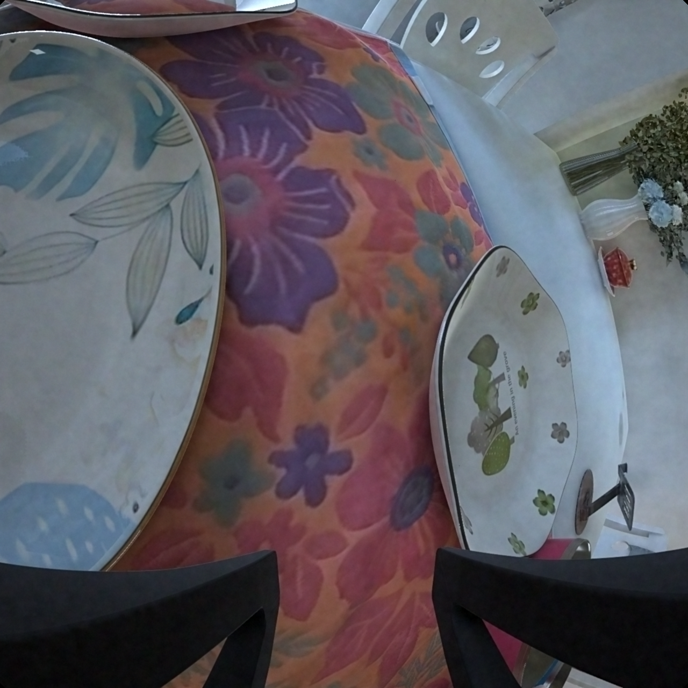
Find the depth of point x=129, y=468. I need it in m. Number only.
0.073

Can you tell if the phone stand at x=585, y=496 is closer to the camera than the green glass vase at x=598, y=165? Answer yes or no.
yes

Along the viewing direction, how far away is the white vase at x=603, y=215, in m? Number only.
0.541

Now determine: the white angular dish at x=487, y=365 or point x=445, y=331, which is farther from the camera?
white angular dish at x=487, y=365

